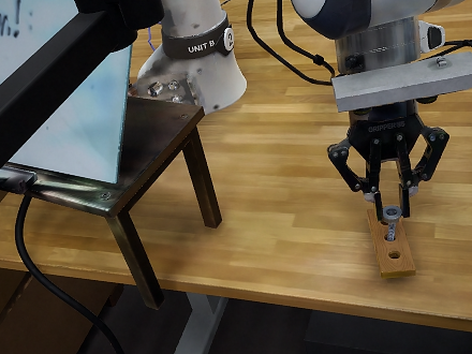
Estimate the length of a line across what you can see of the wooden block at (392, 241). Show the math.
Actual size ≈ 4.2 cm
Edge pixels: (374, 246), (407, 238)
Size in pixels = √((407 − 374)² + (246 − 238)²) = 34 px
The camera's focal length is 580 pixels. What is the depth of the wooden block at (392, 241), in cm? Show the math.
Distance from the camera = focal length × actual size / size in pixels = 580 × 4.2 / 34 = 71.6 cm
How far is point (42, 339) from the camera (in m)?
1.47
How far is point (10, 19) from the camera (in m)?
0.70
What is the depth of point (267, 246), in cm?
80.2
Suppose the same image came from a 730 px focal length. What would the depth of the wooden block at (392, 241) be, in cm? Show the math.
Distance from the camera = focal length × actual size / size in pixels = 730 × 4.2 / 34 = 90.2 cm
